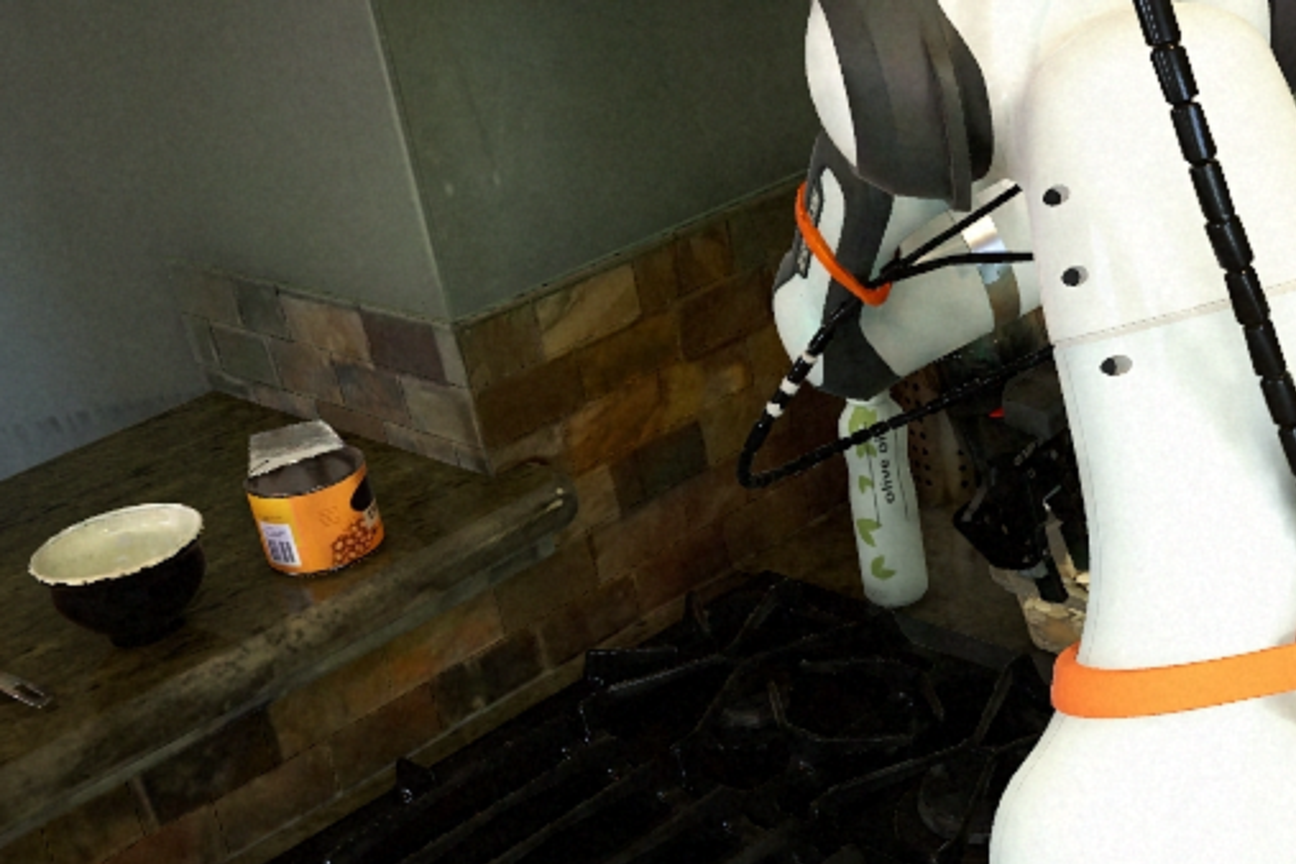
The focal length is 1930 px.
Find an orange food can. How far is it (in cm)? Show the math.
Location: (318, 479)
Endpoints: (253, 514), (370, 481)
Size in the image = √((370 − 253)² + (514 − 481)²) = 122 px
Actual size ≈ 8.2 cm
Distance = focal length × actual size ÷ size in the image = 1930 × 8.2 ÷ 122 = 129.7 cm
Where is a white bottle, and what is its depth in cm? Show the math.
Location: (895, 545)
Endpoints: (853, 522), (917, 513)
Size in the image = √((917 − 853)² + (522 − 513)²) = 65 px
Actual size ≈ 5.0 cm
Distance = focal length × actual size ÷ size in the image = 1930 × 5.0 ÷ 65 = 148.5 cm
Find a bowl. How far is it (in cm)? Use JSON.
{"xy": [136, 599], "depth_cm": 124.0}
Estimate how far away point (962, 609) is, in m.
1.523
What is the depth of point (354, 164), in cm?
140.5
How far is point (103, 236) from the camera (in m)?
1.757
